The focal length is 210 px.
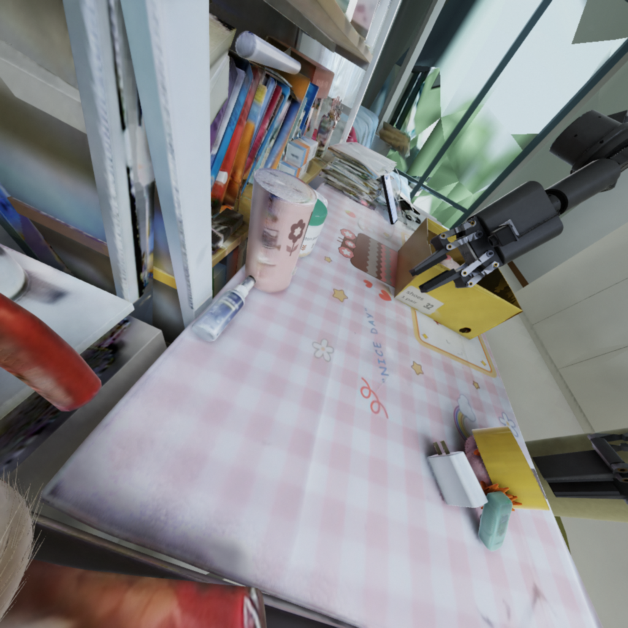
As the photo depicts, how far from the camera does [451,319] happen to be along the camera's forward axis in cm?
48.5

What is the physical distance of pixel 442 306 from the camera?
47.2 cm

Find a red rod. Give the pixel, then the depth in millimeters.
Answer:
[54,379], 127 millimeters

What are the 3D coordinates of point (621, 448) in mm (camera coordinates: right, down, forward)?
(329, 143, 227)

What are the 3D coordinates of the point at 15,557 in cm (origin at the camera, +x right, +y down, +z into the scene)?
(-9.3, 7.5, 6.6)

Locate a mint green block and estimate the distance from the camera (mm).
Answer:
[492, 537], 238 mm

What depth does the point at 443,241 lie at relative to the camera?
1.108 feet

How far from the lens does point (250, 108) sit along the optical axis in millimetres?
344

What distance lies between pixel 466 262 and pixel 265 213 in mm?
335

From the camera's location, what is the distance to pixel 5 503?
0.069 m

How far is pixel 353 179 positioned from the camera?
0.717 m

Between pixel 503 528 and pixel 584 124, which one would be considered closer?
pixel 503 528

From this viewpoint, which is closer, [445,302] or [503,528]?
[503,528]

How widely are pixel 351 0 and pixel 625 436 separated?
2.284 feet

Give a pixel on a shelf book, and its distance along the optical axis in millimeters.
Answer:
(286, 91), 419 millimeters

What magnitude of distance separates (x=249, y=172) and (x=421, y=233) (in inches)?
16.91

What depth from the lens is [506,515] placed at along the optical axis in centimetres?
23.5

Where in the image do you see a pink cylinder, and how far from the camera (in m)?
(276, 226), 0.273 m

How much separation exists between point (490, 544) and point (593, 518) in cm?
49.5

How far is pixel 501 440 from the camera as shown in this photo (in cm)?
27.3

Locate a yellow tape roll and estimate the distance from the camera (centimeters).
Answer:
[492,444], 27.5 centimeters

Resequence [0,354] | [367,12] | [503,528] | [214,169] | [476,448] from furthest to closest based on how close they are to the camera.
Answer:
[367,12]
[214,169]
[476,448]
[503,528]
[0,354]
